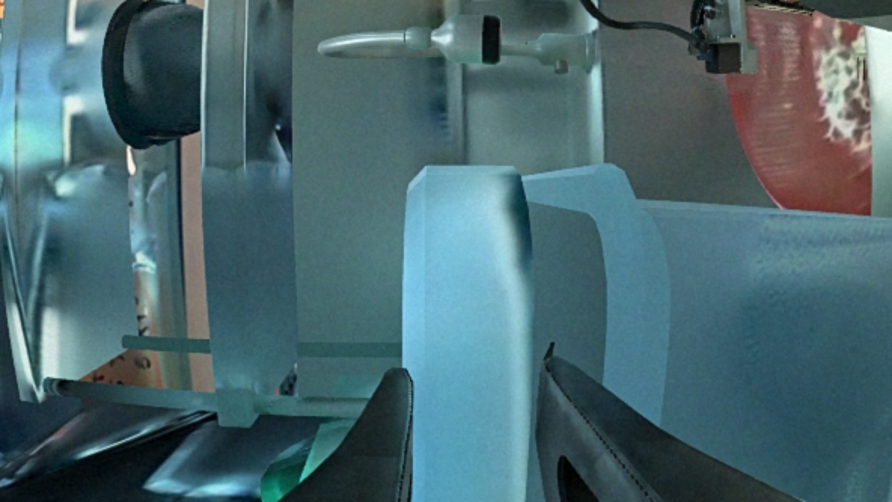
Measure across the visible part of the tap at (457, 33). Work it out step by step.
Real size ≈ 4.0 cm
Endpoints: (455, 63), (459, 15)
Size in pixels = √((459 − 455)² + (63 − 15)²) = 48 px
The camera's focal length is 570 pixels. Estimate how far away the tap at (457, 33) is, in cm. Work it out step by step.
Distance from the camera = focal length × real size ÷ size in pixels = 570 × 4.0 ÷ 48 = 47.5 cm
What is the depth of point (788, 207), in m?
0.52
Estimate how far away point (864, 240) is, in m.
0.12
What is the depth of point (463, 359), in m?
0.10
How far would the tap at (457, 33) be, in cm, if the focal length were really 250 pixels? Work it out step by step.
Distance from the camera = focal length × real size ÷ size in pixels = 250 × 4.0 ÷ 48 = 20.8 cm
